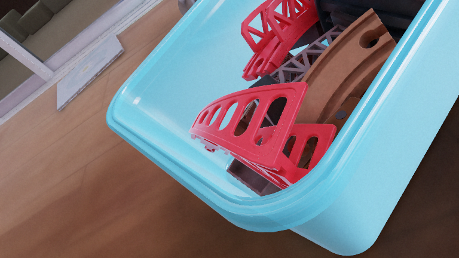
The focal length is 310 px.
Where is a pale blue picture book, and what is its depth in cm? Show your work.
Location: (80, 71)
Opposite edges: (56, 99), (118, 41)
Apparent span = sqrt((118 - 56)^2 + (99 - 41)^2) = 85 px
Actual span: about 22.9 cm
Depth = focal length * actual span / apparent span = 310 * 22.9 / 85 = 83.5 cm
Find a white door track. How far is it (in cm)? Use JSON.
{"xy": [141, 8], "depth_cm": 94.7}
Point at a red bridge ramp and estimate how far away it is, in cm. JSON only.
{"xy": [269, 166], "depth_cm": 14.4}
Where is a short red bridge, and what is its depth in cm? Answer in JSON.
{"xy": [275, 45], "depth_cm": 27.3}
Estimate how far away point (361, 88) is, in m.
0.202
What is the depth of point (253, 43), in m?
0.296
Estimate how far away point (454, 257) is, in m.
0.194
